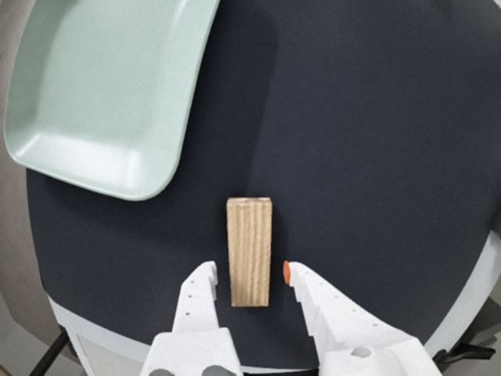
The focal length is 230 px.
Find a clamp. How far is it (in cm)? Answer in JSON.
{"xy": [440, 358], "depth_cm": 16.2}
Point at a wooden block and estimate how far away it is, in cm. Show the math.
Pixel: (252, 276)
Edge pixels: (228, 252), (270, 252)
Size in pixels = 270 - 228 = 42 px
Real size ≈ 2.1 cm
Depth = focal length × real size / size in pixels = 230 × 2.1 / 42 = 11.5 cm
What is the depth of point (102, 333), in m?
0.148
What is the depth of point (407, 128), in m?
0.107
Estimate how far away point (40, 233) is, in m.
0.123
